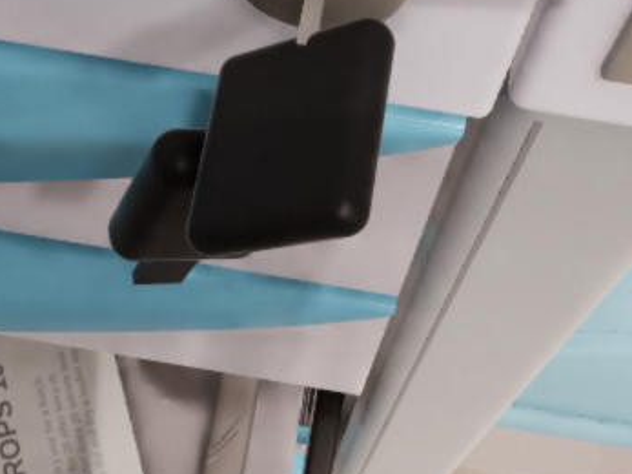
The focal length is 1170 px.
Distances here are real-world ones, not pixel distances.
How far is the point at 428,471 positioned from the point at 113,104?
24.9cm

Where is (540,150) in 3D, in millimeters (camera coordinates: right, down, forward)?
(34, -13, 181)

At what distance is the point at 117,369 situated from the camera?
40.8cm

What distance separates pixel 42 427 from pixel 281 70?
0.293m

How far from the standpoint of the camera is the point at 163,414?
1.380 ft

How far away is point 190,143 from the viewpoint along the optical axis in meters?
0.140

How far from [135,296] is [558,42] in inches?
5.06

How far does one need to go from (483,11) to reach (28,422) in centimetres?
29.5

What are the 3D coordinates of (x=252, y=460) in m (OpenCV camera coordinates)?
(-0.018, 0.061, 0.318)

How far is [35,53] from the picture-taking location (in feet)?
0.565

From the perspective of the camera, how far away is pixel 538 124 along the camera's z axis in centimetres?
17.3

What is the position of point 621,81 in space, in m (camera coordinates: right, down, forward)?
(0.039, -0.020, 0.153)

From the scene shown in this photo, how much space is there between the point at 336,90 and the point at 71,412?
298 millimetres

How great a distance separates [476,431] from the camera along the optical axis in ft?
1.106

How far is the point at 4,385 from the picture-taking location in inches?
15.85

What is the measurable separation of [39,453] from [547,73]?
28.5cm

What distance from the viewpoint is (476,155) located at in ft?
0.633

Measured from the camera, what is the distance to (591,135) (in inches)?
6.86

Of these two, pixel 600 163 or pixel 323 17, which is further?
pixel 600 163
